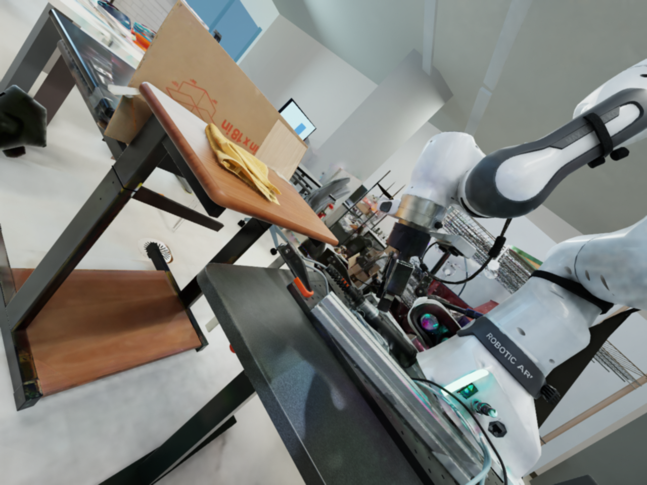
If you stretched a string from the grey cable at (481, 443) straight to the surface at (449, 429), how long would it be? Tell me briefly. Looks like 5.3 cm.
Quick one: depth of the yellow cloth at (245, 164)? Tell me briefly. It's 52.4 cm away.
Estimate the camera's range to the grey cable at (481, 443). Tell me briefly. 32.2 cm, roughly.
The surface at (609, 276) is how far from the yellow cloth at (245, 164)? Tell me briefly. approx 61.0 cm
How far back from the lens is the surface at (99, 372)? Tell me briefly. Close to 71.0 cm.
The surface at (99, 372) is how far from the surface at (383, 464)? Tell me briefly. About 81.9 cm apart.
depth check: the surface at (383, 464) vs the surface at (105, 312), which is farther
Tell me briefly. It would be the surface at (105, 312).
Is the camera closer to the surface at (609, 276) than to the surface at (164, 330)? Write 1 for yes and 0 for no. 1
